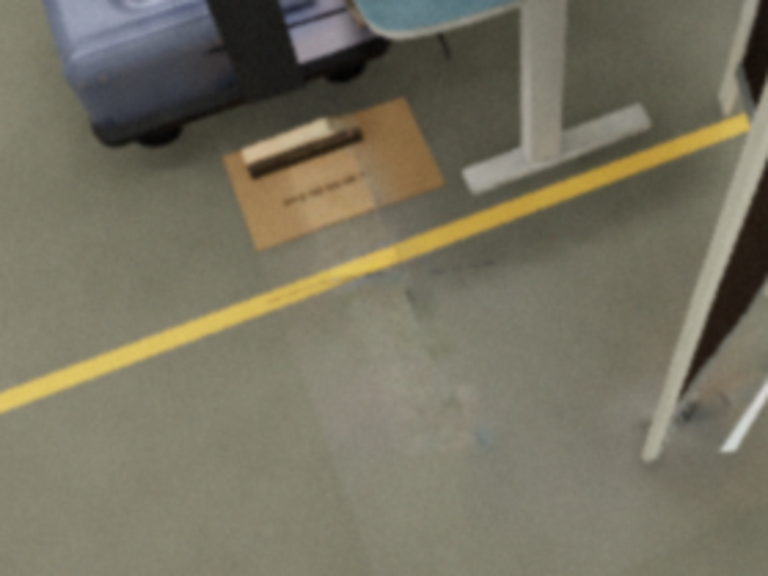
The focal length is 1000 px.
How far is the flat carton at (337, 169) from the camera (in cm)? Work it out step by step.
Real size ≈ 47.0 cm
Edges: (239, 204), (423, 139)
Size in pixels = √((423 − 239)² + (204 − 139)²) = 195 px
Distance = focal length × real size / size in pixels = 1000 × 47.0 / 195 = 241.0 cm
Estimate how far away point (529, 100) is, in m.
2.192
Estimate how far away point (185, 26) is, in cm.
218.2
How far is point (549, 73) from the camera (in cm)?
213.2
